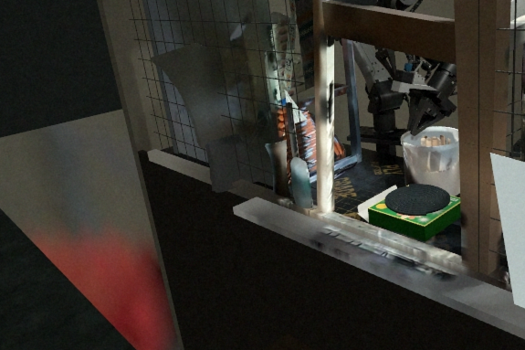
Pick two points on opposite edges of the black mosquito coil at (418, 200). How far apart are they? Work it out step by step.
Physical size ≈ 12.7 cm
Endpoints: (384, 200), (450, 200)
Size in pixels = 450 − 384 = 66 px
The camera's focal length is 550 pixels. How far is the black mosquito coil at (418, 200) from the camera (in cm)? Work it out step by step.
Distance = focal length × physical size ÷ size in pixels = 550 × 12.7 ÷ 66 = 105.8 cm
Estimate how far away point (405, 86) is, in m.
1.15
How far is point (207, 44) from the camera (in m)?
1.31
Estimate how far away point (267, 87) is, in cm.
118.7
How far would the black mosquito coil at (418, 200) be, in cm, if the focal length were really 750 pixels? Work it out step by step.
Distance = focal length × physical size ÷ size in pixels = 750 × 12.7 ÷ 66 = 144.3 cm
